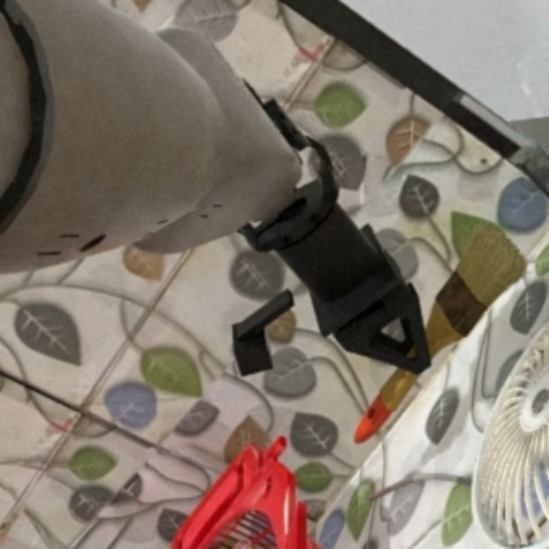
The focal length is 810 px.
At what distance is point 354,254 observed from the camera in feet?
1.857

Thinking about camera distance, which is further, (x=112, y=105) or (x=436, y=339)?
(x=436, y=339)

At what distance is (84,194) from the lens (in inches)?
10.25

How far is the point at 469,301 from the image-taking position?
59.3cm

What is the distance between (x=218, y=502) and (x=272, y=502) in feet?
0.374

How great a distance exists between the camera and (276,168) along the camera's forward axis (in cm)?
42.3

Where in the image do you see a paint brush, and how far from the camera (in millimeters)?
(491, 267), 587 millimeters

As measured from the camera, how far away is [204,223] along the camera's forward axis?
0.432 metres

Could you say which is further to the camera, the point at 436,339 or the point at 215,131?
the point at 436,339

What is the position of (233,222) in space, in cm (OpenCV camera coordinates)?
(-2.3, -3.1, 47.8)

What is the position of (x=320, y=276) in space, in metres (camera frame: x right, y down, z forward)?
(0.033, 0.002, 0.568)

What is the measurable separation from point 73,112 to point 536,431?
35.9 cm

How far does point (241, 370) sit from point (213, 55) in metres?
0.252

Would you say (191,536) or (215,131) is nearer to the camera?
(215,131)

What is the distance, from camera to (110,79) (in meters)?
0.260

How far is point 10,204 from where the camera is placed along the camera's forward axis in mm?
371

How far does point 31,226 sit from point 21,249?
12 mm

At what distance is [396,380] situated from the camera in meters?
0.637
